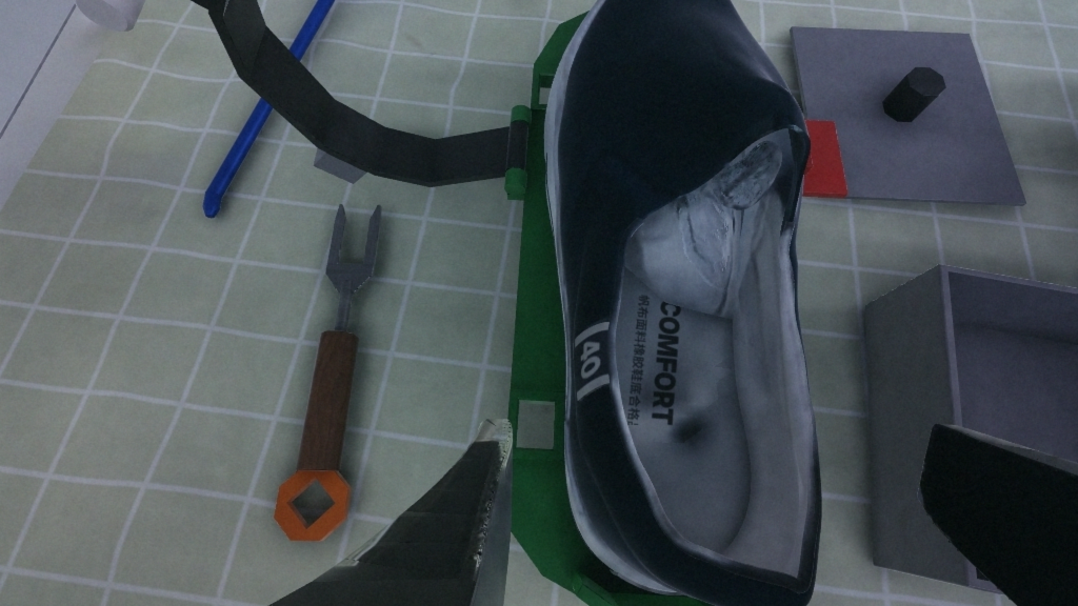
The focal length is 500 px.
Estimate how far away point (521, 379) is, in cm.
20.1
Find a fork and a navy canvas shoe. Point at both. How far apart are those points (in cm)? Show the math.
Fork: pixel (325, 398), depth ≈ 22.5 cm
Navy canvas shoe: pixel (664, 132), depth ≈ 16.1 cm
Offset across the image ≈ 16.8 cm
Depth offset = 22.5 − 16.1 = 6.4 cm
Total distance = √(offset across the image² + depth offset²) = √(16.8² + 6.4²) = 18.0 cm
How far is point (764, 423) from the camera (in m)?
0.163
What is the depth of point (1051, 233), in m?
0.277
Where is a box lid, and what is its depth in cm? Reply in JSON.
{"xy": [893, 127], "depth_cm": 29.0}
